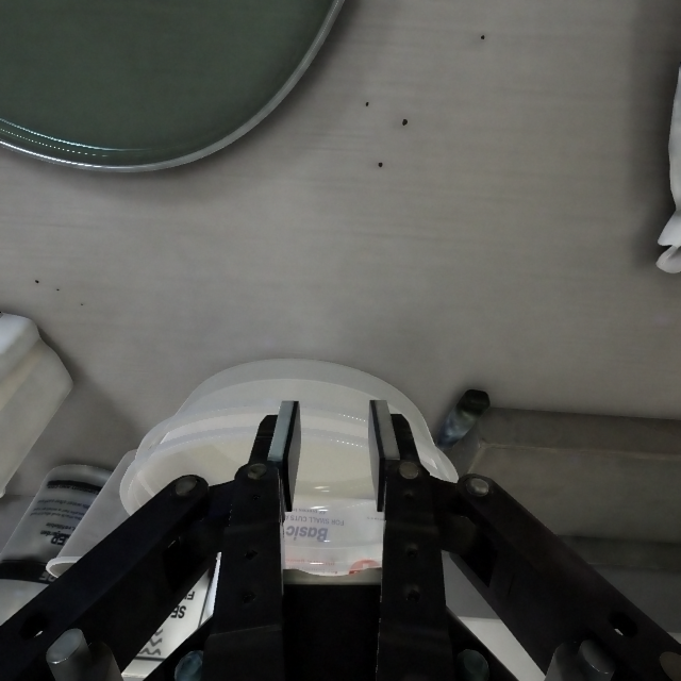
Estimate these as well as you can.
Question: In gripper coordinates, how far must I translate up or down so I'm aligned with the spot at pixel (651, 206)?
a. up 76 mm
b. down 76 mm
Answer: a

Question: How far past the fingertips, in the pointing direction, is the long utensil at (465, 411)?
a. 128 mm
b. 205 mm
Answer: a

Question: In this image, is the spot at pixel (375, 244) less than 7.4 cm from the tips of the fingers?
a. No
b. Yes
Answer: a

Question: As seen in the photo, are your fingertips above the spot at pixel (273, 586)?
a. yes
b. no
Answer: a

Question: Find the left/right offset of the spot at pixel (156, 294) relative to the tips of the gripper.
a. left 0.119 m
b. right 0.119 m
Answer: a

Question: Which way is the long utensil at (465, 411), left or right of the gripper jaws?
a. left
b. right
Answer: b

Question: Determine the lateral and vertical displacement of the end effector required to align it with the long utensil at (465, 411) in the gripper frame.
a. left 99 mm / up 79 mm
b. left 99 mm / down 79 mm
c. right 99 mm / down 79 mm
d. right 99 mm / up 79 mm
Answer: c

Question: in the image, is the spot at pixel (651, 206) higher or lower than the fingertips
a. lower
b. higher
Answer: b

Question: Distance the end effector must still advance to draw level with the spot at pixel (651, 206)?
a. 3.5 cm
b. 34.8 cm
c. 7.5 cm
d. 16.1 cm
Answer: c

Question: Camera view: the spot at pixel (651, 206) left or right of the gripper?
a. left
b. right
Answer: b

